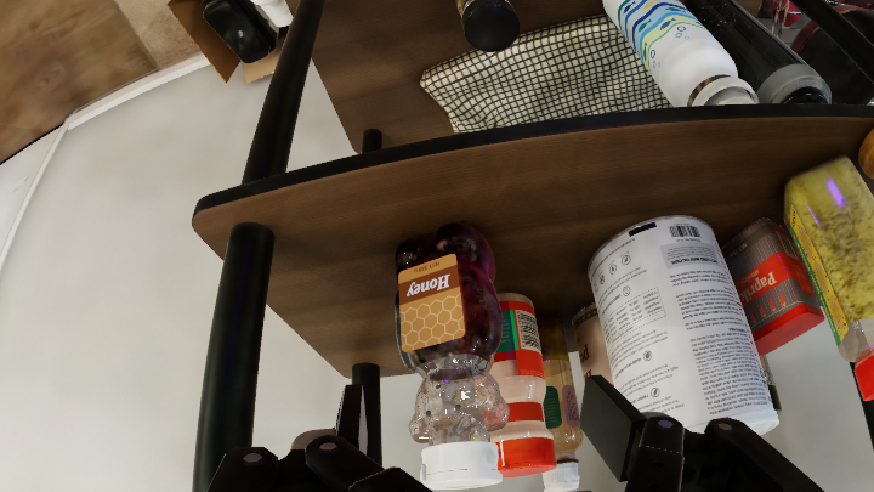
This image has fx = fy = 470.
- The honey bottle at <449, 275>: how wide? [inches] Number only.
= 2.4
- Let me check the distance from the honey bottle at <449, 275> to the white round canister at <705, 331>. [inches] Number only.
= 6.0
- How far would I have to move to get from the seasoning bottle at <847, 261> to the white water bottle at <698, 57> in a straight line? [inches] Number only.
= 8.6
- I want to know how far the seasoning bottle at <847, 261> is from the camera. [inches] Number only.
= 7.5
- Give the depth of the white water bottle at <698, 57> relative to the camera. [inches] Number only.
= 12.2
